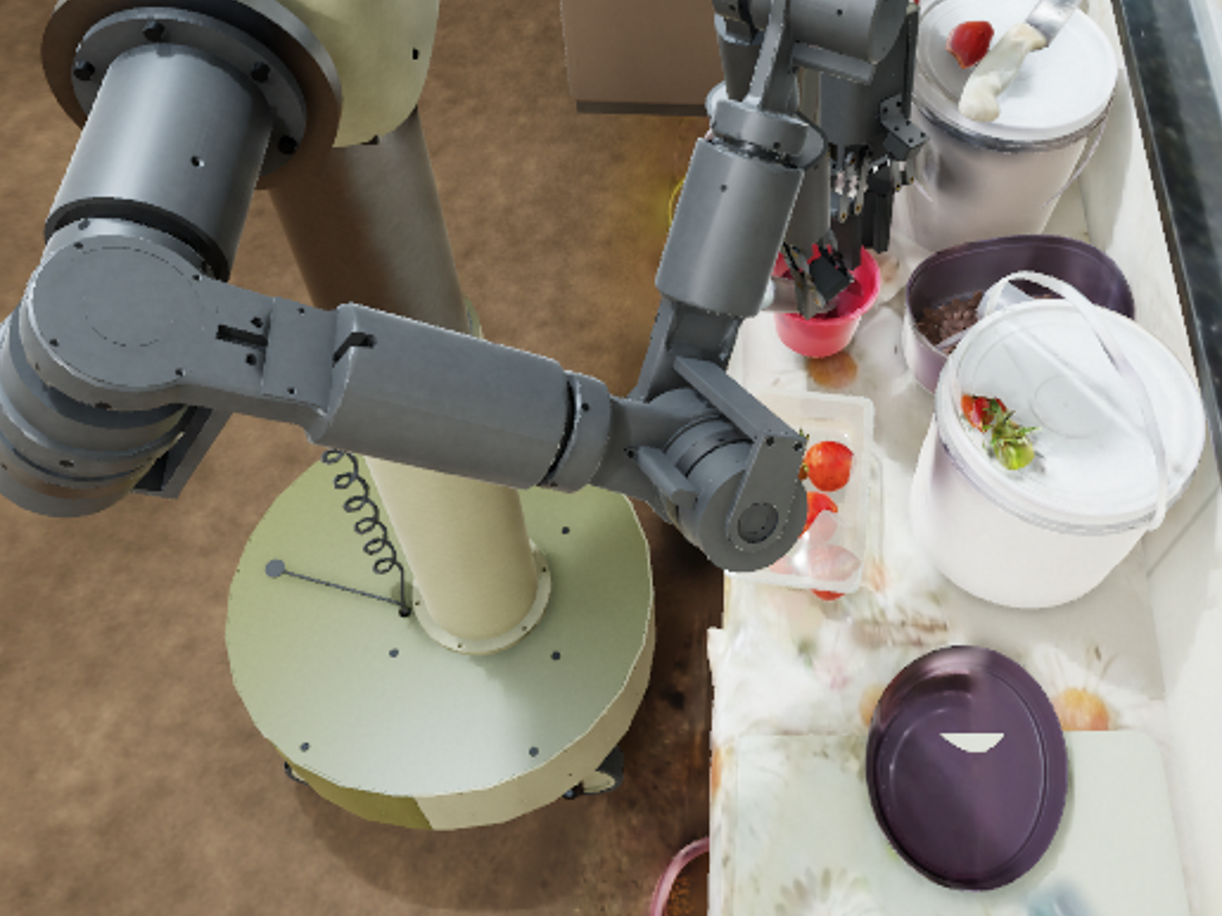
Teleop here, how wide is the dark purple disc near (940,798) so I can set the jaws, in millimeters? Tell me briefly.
Around 143mm, I'd say.

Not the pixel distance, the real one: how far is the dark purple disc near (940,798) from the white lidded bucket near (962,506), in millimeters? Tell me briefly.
approx 209mm

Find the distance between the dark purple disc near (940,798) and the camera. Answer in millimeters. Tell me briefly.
About 901mm from the camera.

